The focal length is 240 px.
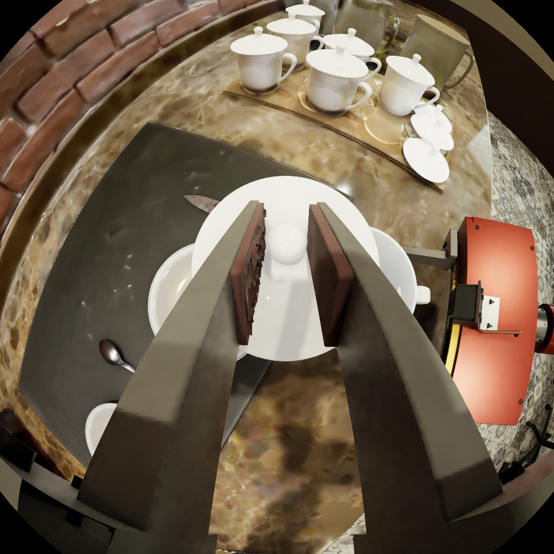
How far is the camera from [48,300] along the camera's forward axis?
27.9 centimetres

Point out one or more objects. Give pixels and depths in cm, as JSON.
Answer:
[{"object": "white tea mug", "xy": [330, 94], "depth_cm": 29.4}, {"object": "lid", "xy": [421, 124], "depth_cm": 31.4}, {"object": "knife", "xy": [206, 205], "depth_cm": 30.6}]

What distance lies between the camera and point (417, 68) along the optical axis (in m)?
0.250

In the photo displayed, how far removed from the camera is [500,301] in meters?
0.127

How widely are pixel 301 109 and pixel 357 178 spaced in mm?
168

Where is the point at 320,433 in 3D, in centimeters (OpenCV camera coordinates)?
(5.5, 19.9, 25.9)

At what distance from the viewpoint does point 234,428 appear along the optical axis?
0.852 ft

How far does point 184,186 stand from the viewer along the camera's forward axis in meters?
0.317

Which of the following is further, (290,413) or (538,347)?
(290,413)

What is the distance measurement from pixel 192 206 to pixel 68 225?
258 mm

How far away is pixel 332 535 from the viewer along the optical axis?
0.713ft

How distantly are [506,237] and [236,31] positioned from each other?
2.706 feet

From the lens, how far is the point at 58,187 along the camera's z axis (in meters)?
0.327

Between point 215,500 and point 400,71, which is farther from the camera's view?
point 400,71

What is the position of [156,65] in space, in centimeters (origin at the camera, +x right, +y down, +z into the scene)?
(-27.7, -48.6, 35.4)

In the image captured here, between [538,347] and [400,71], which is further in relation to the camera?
[400,71]

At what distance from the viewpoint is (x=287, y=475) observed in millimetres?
246

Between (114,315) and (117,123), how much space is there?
40.2cm
